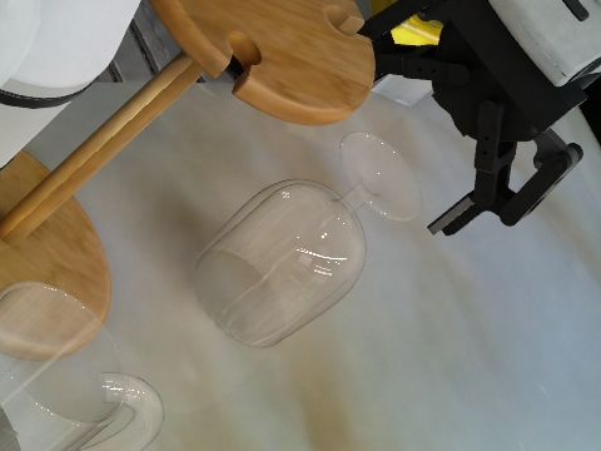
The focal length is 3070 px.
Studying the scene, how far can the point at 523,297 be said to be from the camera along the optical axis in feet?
7.028

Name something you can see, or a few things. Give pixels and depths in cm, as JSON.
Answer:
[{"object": "clear wine glass", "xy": [276, 296], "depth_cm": 186.1}]

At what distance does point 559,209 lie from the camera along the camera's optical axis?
224.1 centimetres

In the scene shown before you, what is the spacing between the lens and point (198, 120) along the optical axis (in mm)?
2001

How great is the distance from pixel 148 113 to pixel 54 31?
1.711 feet

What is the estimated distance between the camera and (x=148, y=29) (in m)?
2.025

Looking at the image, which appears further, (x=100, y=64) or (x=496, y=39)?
(x=496, y=39)

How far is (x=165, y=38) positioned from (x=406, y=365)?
268 mm

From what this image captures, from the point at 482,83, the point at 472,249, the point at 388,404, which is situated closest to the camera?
the point at 482,83

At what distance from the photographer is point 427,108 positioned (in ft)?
7.221

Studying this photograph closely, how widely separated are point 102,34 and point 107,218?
68.3 cm

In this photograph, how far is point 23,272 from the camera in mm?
1770

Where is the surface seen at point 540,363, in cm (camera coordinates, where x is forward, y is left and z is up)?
(210.7, -16.4, -9.5)

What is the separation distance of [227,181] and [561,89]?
0.353 m

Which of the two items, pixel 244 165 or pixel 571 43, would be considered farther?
pixel 244 165

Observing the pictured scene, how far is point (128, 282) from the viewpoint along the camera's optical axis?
185.4 cm

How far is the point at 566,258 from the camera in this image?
2.210m

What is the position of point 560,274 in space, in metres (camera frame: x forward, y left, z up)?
(2.191, -0.185, -0.035)
